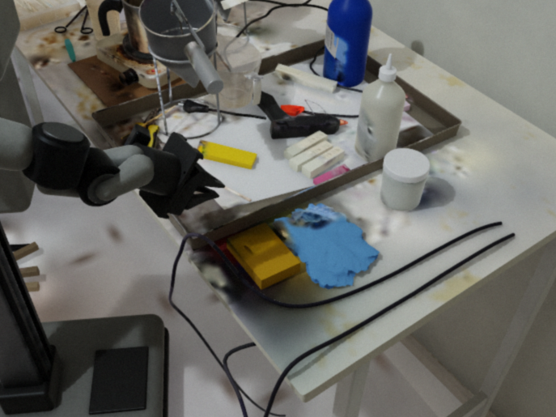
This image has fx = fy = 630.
In this image, the depth of the large metal tray @ (218, 226) is roughly 105.8 cm.
Depth-wise, of the black glue gun @ (297, 128) and the blue cloth @ (318, 240), the nearer is the blue cloth.
Depth comparison of the surface at (300, 86) and the small jar @ (400, 177): the farther is the surface at (300, 86).
The camera depth at the surface at (183, 39) is 106.7 cm.
